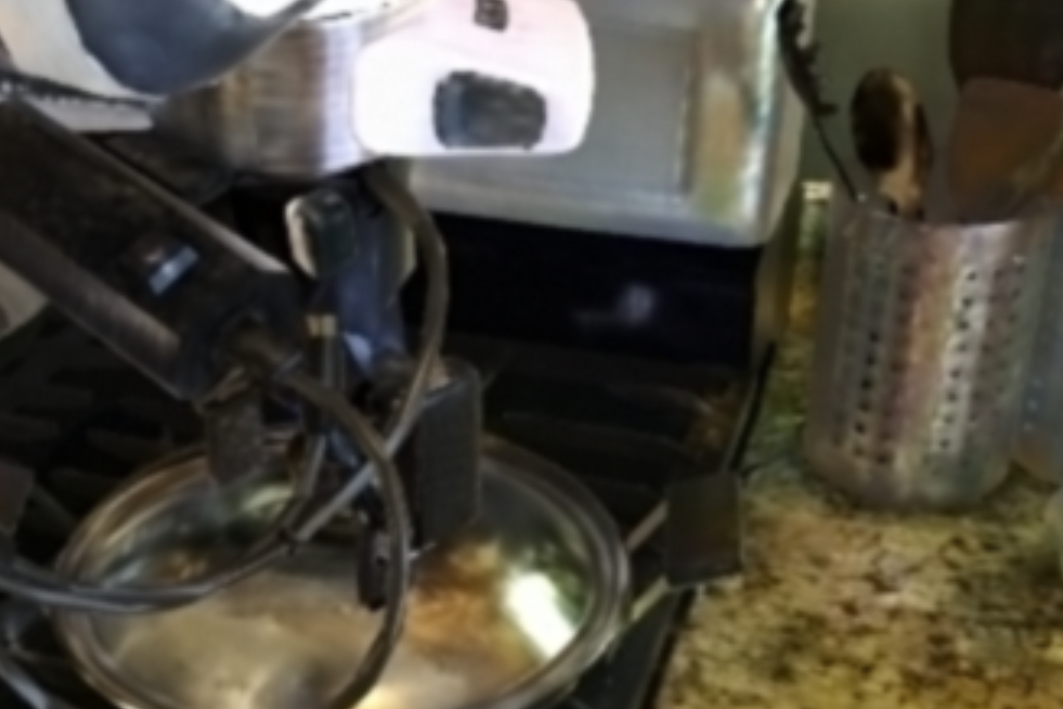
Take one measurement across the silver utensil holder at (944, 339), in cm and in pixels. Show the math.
Physical size ≈ 11.6 cm
Opposite edges: (819, 307), (1029, 346)
Apparent size = √((1029 - 819)² + (346 - 307)²) = 214 px
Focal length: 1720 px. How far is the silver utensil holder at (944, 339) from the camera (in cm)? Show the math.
Depth = focal length × physical size / apparent size = 1720 × 11.6 / 214 = 93.2 cm
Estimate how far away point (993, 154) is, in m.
0.96
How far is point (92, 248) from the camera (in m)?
0.46
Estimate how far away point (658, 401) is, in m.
1.07
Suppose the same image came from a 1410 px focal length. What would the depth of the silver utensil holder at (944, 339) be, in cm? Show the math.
Depth = focal length × physical size / apparent size = 1410 × 11.6 / 214 = 76.4 cm
